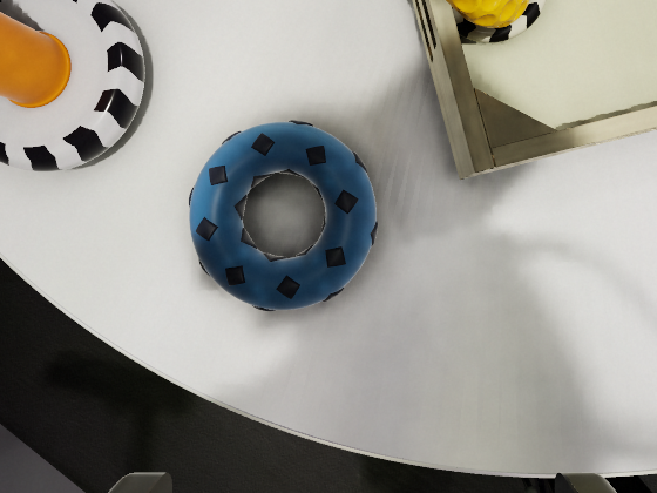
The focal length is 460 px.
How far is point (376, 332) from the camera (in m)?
0.249
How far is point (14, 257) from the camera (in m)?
0.263
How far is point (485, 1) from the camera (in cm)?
19.4
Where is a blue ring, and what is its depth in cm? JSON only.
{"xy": [221, 202], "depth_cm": 22.9}
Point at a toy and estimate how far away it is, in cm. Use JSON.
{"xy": [69, 90], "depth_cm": 23.7}
